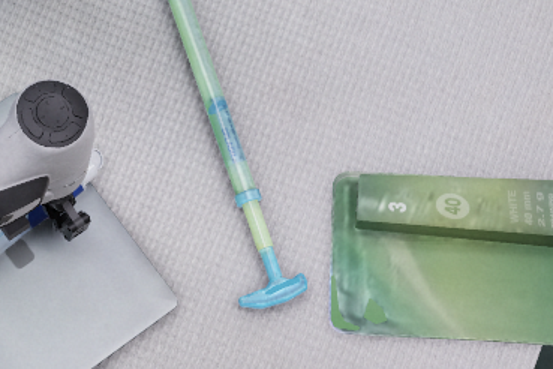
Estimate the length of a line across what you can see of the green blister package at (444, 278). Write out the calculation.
Real size ≈ 18.3 cm
Edges: (442, 338), (449, 175)
Apparent size = √((449 - 442)² + (338 - 175)²) = 163 px
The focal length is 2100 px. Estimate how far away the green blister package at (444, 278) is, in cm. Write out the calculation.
Distance = focal length × real size / apparent size = 2100 × 18.3 / 163 = 235.8 cm
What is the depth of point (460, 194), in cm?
234.7
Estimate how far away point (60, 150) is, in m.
1.992
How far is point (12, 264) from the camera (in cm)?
231.6
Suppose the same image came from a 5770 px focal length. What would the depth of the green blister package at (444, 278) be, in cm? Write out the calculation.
Distance = focal length × real size / apparent size = 5770 × 18.3 / 163 = 647.8 cm
